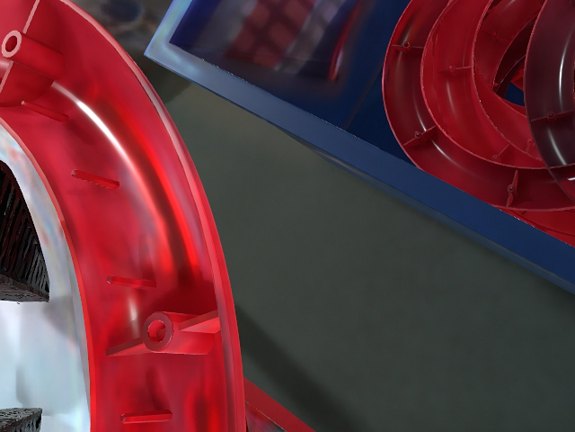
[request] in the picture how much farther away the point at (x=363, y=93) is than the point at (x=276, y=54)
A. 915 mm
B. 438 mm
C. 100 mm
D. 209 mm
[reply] D
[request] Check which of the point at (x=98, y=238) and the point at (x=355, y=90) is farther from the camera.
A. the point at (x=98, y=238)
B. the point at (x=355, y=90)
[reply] B
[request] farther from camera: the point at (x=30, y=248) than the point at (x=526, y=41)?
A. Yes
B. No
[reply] B
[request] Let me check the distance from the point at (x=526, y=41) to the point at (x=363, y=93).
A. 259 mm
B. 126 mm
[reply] A
